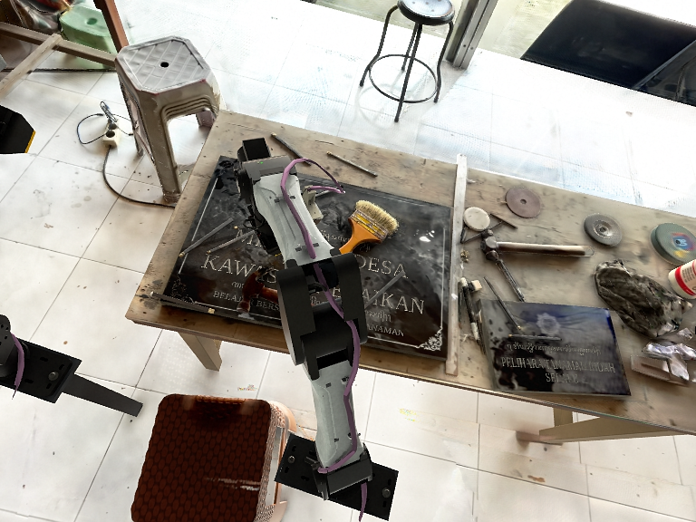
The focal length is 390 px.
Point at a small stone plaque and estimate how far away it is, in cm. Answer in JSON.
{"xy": [599, 367], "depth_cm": 87.4}
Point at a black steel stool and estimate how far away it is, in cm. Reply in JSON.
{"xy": [440, 15], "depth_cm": 176.1}
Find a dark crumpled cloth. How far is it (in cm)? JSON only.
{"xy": [641, 291], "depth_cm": 96.9}
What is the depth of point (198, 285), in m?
0.820
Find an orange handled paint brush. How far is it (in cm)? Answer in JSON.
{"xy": [372, 226], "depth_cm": 93.2}
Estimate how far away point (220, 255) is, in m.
0.859
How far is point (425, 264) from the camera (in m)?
0.928
